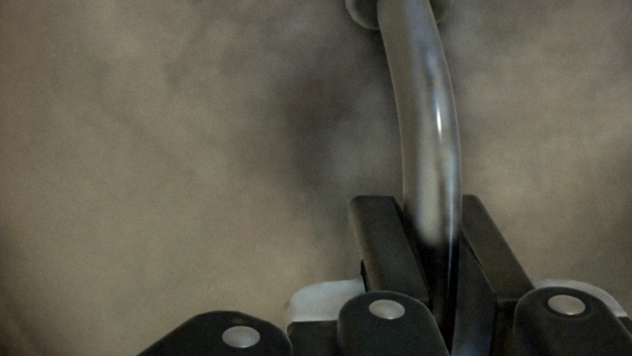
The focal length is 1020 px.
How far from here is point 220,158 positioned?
188mm

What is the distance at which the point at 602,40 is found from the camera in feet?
0.621

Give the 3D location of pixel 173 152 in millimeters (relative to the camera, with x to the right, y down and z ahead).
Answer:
(-26, -5, 188)

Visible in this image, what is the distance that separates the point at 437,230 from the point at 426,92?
0.068 feet

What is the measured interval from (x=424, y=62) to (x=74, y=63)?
0.218 ft

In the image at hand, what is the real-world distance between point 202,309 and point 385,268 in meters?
0.070

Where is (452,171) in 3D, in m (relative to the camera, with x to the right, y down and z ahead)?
(0.020, -0.001, 0.148)

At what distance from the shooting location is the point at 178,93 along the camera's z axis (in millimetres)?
184

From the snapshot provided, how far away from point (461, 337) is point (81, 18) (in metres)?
0.087

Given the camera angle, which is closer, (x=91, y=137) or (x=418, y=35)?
(x=418, y=35)

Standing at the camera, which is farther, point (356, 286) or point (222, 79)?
point (222, 79)

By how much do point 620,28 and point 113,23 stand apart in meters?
0.093

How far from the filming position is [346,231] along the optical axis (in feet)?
0.644

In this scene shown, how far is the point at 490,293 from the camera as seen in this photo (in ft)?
0.445

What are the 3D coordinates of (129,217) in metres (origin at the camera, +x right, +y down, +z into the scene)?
(-0.035, 0.007, 0.193)

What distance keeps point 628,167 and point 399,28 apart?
6.4 cm

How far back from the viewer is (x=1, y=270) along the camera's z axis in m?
0.202

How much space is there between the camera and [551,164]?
196 mm

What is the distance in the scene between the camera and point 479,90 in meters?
0.188

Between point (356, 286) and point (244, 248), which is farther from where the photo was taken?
point (244, 248)

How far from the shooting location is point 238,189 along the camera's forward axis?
191 millimetres
